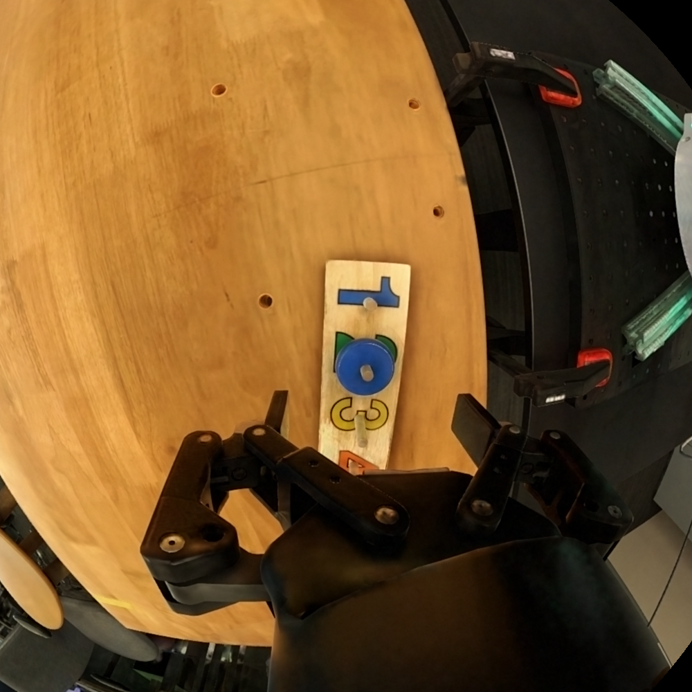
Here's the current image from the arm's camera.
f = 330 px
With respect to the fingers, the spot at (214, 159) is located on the left.
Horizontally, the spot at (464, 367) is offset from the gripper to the right.
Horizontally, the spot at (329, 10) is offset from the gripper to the left.
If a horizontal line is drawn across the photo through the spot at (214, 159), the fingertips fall below it.
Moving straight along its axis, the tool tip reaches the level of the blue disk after 0.04m.
